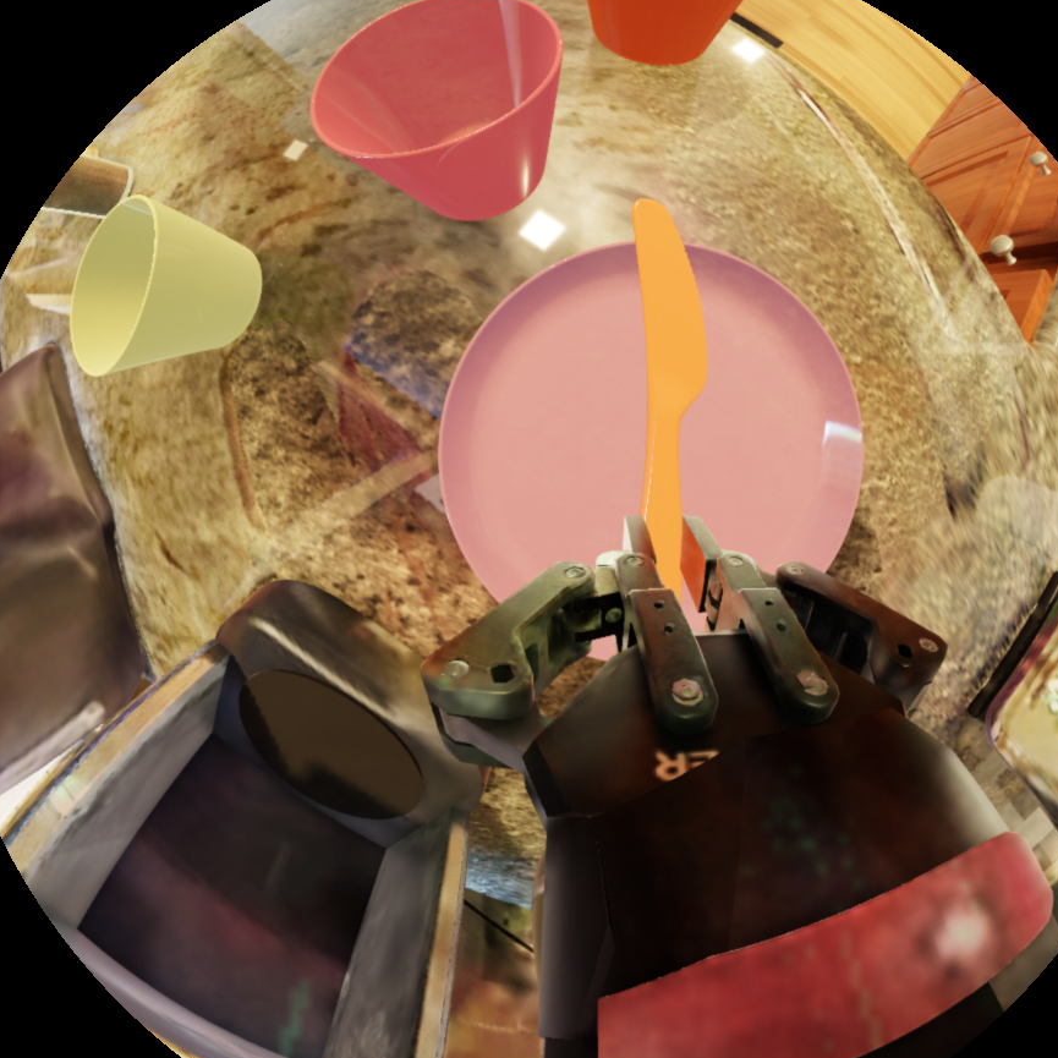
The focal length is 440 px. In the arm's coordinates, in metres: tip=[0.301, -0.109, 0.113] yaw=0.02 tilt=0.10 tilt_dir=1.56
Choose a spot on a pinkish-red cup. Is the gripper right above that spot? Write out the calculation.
Pinkish-red cup: pixel (448, 132)
Where the gripper would land: (649, 519)
Gap right in the picture ≈ -0.086 m
Gap up in the picture ≈ 0.189 m
Picture right, in the arm's axes = (cos(yaw), sin(yaw)) = (cos(0.02), sin(0.02)) = (1.000, 0.020)
Picture up, in the arm's axes = (-sin(yaw), cos(yaw)) = (-0.020, 1.000)
Move = gap right · picture right + gap up · picture up = -0.086 · (1.000, 0.020) + 0.189 · (-0.020, 1.000) = (-0.090, 0.187) m
New position = tip + move = (0.301, -0.109) + (-0.090, 0.187) = (0.211, 0.078) m
Distance to move = √((-0.090)² + 0.187²) = 0.208 m
Lined up (within 0.02 m)? 0.208 ≥ 0.02, so no
